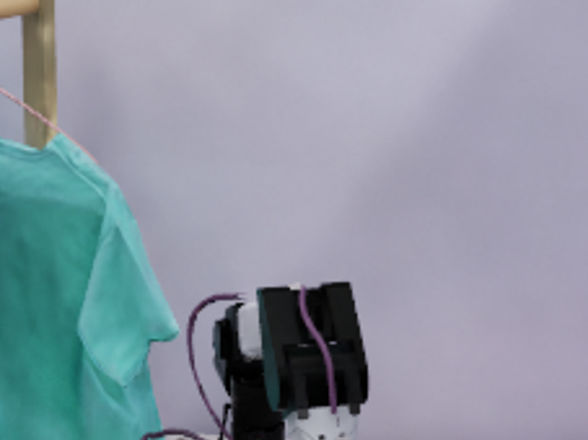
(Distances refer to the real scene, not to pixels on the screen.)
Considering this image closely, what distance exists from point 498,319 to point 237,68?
422 mm

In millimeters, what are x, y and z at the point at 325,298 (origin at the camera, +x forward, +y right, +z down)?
(3584, 31, 78)

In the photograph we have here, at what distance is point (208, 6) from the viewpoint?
411.4cm

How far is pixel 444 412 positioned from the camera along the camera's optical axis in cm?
424.8

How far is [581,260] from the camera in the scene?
416.1cm

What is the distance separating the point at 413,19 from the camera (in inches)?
160.94

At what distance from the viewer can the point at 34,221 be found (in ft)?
13.012

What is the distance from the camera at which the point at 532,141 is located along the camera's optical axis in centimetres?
411.9

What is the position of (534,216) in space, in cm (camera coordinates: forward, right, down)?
(415.0, 27.4, -0.5)

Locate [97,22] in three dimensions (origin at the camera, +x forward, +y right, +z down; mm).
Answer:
(4138, -225, -227)

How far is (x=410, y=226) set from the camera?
4174mm

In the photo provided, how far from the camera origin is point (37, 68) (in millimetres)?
4036

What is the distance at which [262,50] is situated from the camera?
412.4cm
